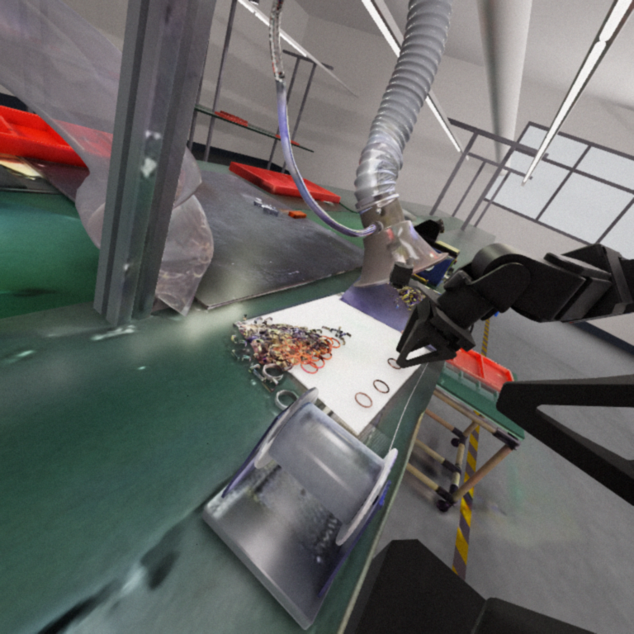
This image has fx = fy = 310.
Measured from the camera, the metal reel at column 309, row 518 is 9.1 in away.
Measured from the camera, the thin flexible hose at column 277, row 14 is 14.1 in away.
Measured from the camera, the spot at pixel column 8, row 560 is 6.5 in away.
Measured from the camera, the white paper sheet at column 373, row 353 is 19.1 in away.
Measured from the camera, the spot at pixel column 149, row 466 is 9.1 in away.
Measured from the camera, the spot at pixel column 183, row 422 is 10.6 in away.
Of the spot at pixel column 167, row 330 and the spot at pixel column 226, row 560, the shallower in depth is the spot at pixel column 226, row 560.
